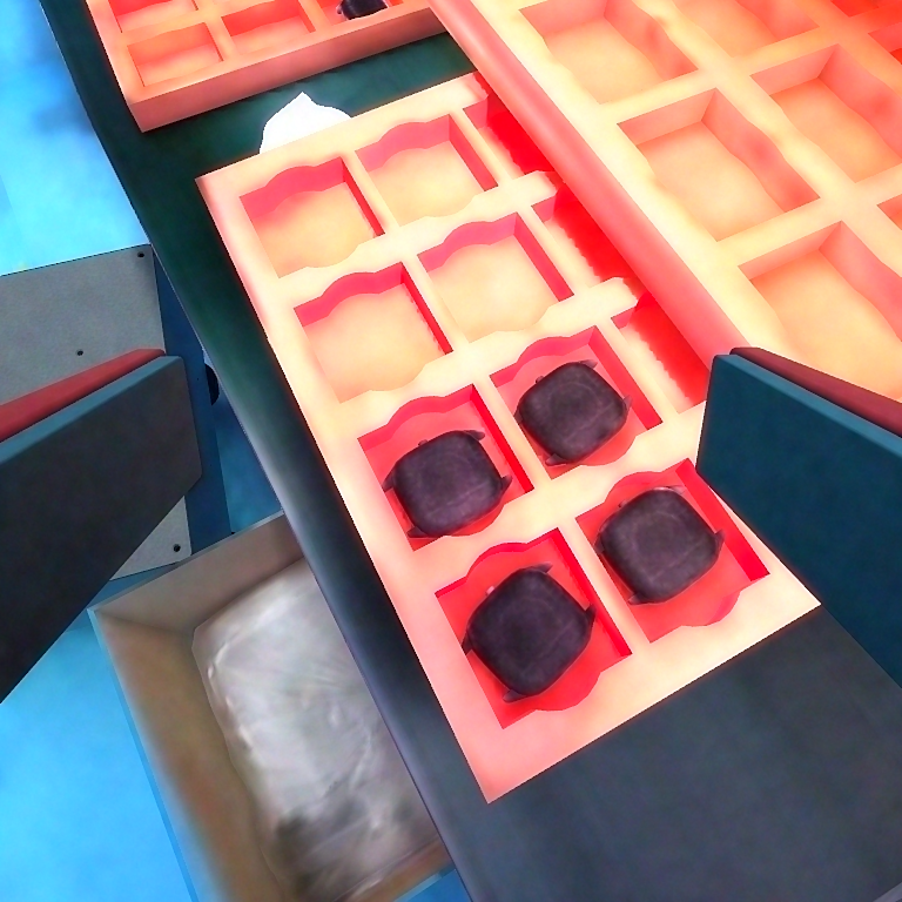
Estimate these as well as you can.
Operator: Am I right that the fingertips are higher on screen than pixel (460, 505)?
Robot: Yep
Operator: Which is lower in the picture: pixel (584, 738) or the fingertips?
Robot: Pixel (584, 738)
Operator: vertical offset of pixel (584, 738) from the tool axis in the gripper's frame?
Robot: Down by 15.8 cm
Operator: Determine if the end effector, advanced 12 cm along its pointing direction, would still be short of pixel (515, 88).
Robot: Yep
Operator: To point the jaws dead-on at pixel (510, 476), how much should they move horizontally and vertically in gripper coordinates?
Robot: Right by 3.0 cm, down by 8.4 cm
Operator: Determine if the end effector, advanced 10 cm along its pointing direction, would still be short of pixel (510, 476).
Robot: Yep
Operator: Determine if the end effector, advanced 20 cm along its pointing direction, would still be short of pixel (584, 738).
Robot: Nope
